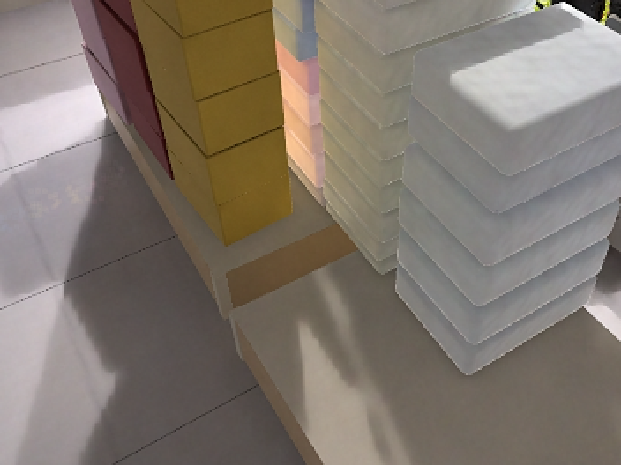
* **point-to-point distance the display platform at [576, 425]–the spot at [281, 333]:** 70 cm.
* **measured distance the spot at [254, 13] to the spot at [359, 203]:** 53 cm.
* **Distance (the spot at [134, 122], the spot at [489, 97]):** 137 cm.
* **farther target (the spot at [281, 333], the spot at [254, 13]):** The spot at [281, 333].
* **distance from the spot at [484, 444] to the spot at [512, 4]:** 93 cm.
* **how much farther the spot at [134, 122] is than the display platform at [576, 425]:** 74 cm.
